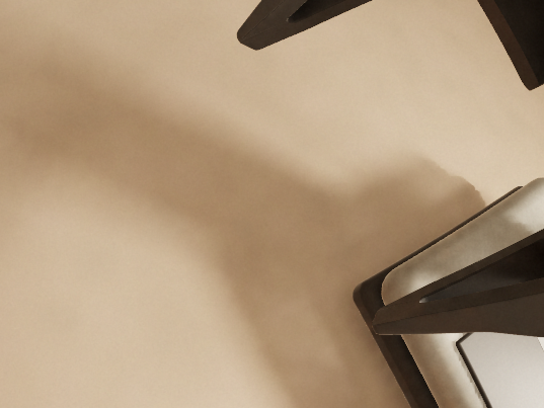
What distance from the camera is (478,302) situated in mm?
98

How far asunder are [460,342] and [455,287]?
0.52 meters

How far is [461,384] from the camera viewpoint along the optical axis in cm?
55.5

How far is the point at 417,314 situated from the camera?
0.358ft

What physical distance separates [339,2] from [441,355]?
569mm

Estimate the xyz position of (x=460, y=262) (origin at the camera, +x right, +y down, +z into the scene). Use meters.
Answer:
(0.286, 0.089, 0.624)

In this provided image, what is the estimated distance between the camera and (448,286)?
121 millimetres

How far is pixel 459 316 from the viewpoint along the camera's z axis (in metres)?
0.10

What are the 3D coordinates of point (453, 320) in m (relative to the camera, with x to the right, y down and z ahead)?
(0.045, 0.029, 0.101)

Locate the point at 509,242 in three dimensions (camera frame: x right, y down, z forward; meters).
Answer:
(0.395, 0.064, 0.662)

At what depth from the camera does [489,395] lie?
1.786ft

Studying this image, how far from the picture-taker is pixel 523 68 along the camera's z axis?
0.12 metres

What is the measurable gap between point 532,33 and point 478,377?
576 mm

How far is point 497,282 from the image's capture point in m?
0.12

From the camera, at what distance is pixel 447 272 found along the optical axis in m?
0.61
